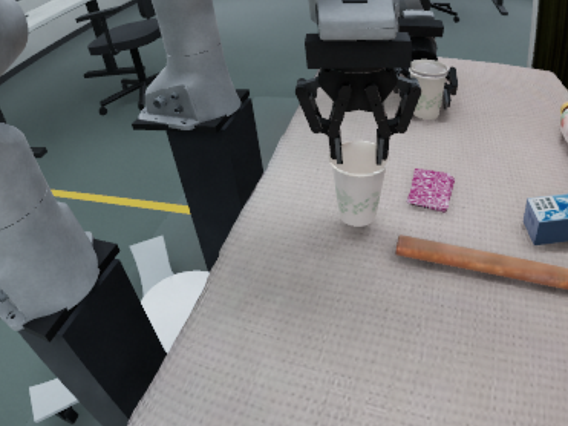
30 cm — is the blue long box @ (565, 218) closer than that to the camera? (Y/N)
N.
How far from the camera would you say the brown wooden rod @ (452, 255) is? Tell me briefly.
49.6 cm, roughly.
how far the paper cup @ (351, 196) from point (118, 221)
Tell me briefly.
Somewhere around 144.3 cm.
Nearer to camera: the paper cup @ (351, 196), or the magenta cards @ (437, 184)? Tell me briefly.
It looks like the paper cup is nearer.
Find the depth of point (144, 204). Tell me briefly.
Looks like 181.0 cm.
